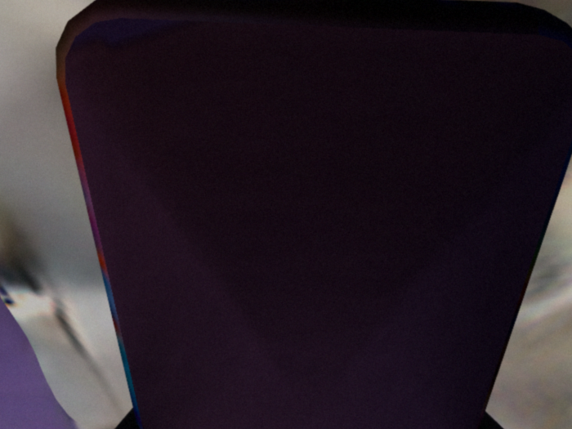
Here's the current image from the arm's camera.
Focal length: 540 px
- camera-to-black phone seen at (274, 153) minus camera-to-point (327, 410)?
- Approx. -0.032m.
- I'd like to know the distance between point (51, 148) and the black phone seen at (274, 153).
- Approx. 0.129m.
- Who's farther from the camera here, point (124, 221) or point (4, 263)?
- Point (4, 263).
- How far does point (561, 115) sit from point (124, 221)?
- Approx. 0.065m.
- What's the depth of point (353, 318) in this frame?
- Approx. 0.094m.
